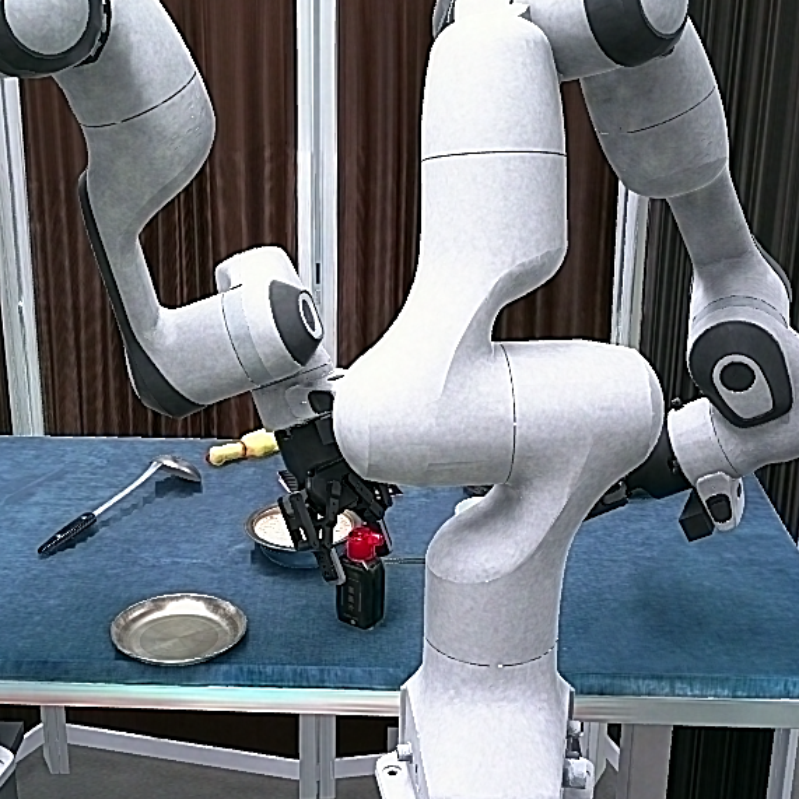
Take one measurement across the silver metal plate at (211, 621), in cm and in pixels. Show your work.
Actual span ≈ 13.8 cm
Opposite edges: (110, 629), (246, 629)
Span in pixels = 246 - 110 = 136 px
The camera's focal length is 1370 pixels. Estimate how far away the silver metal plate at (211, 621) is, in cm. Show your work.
Distance = focal length × actual span / span in pixels = 1370 × 13.8 / 136 = 139.0 cm
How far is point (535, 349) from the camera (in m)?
1.040
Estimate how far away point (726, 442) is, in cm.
132.9
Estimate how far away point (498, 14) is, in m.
1.016
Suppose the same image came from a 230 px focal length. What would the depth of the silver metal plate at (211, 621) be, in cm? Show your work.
Distance = focal length × actual span / span in pixels = 230 × 13.8 / 136 = 23.3 cm
